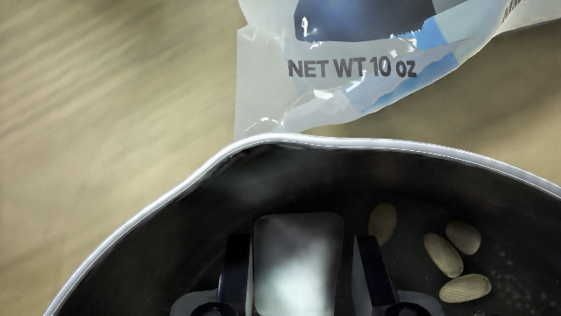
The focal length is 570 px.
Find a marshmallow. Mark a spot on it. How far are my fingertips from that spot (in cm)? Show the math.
Where the fingertips would meet: pixel (302, 259), depth ≈ 17.8 cm
Marshmallow: pixel (309, 265), depth ≈ 16.4 cm
Forward = object depth - fingertip depth = 16.4 - 17.8 = -1.4 cm
Right of the fingertips ≈ 0.2 cm
Down from the fingertips ≈ -0.1 cm
Distance = √(forward² + right² + down²) = √((-1.4)² + 0.2² + (-0.1)²) = 1.4 cm
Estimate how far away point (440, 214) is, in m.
0.189
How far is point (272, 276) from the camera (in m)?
0.166
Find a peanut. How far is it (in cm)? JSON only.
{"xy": [379, 219], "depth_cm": 18.6}
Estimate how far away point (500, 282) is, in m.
0.183
